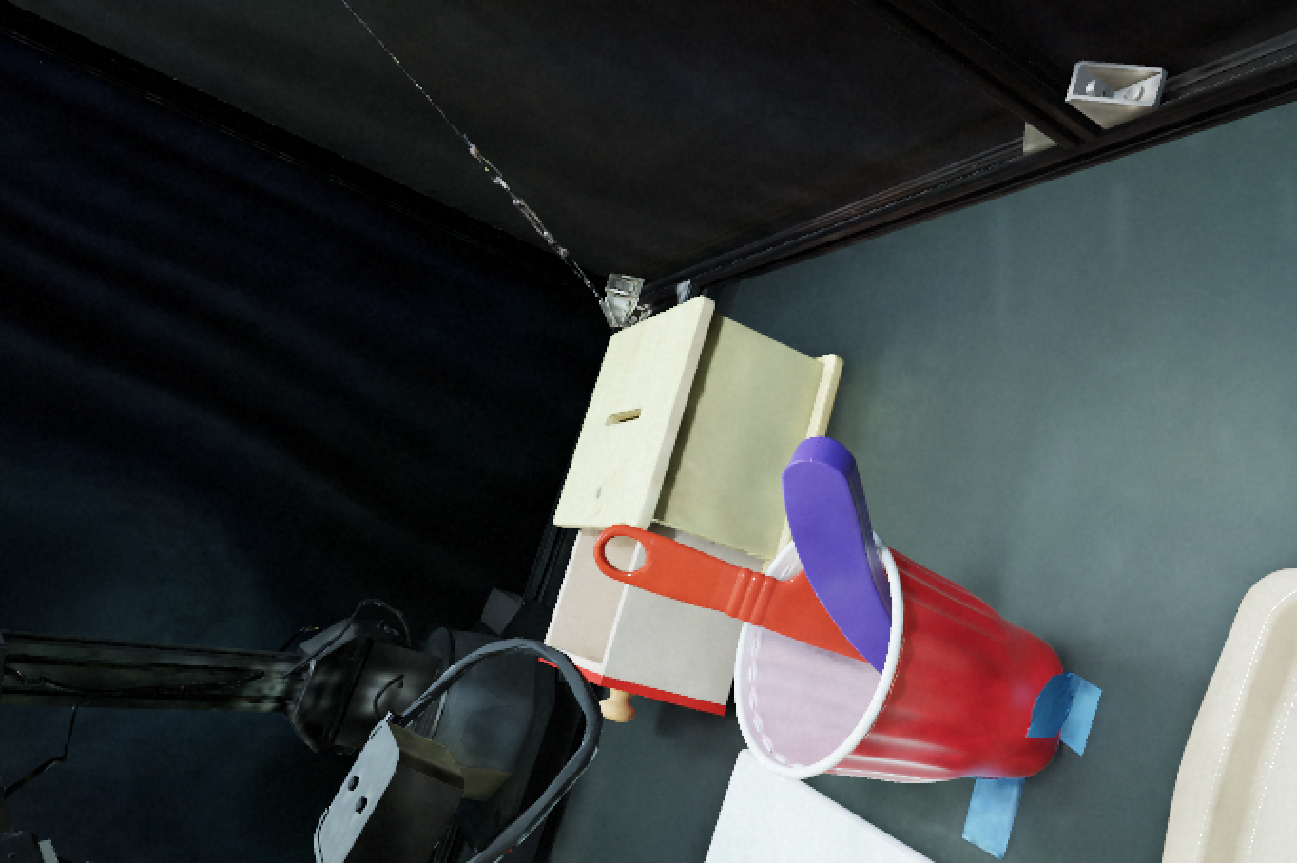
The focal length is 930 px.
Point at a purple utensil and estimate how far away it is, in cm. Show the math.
Pixel: (845, 594)
Edges: (802, 567), (876, 547)
Span in pixels = √((876 - 802)² + (567 - 547)²) = 77 px
Real span ≈ 2.8 cm
Distance = focal length × real span / span in pixels = 930 × 2.8 / 77 = 33.8 cm
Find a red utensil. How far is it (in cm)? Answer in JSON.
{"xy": [767, 605], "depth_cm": 39.0}
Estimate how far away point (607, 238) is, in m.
0.875
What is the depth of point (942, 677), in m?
0.327
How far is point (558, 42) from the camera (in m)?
0.564
